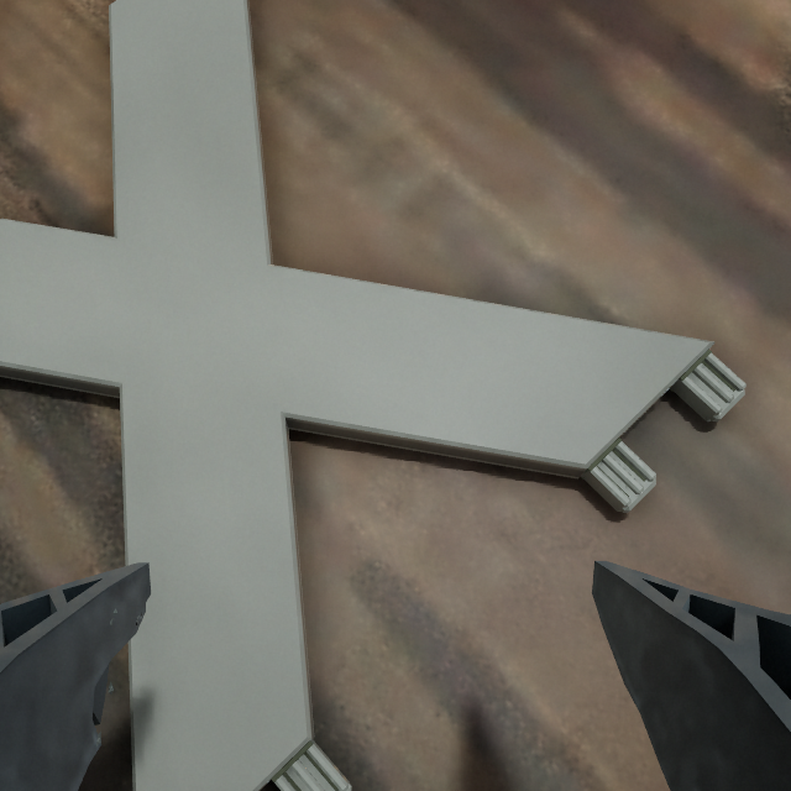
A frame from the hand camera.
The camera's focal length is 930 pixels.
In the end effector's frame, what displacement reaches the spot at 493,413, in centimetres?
2.3 cm to the right, then 0.1 cm up, then 6.8 cm forward.

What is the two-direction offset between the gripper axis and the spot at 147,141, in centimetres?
4.9 cm to the left, then 5.2 cm up.

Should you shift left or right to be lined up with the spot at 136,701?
Left.

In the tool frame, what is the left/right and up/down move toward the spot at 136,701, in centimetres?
4.2 cm to the left, then 4.3 cm down.

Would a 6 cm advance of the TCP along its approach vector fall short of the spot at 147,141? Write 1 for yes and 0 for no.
1

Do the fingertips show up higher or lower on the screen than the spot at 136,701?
Higher.

